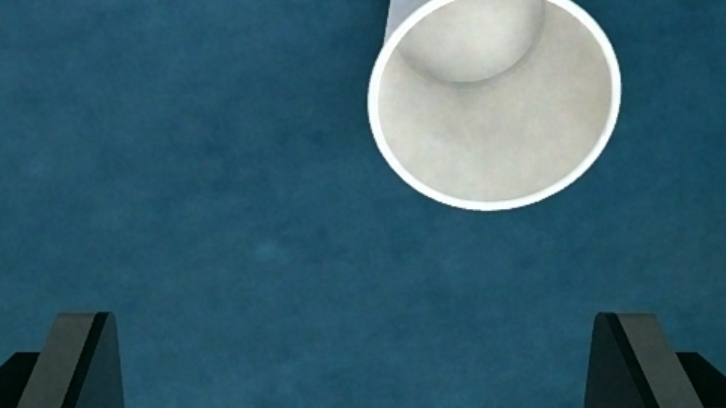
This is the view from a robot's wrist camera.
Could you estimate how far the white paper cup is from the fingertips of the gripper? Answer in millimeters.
239
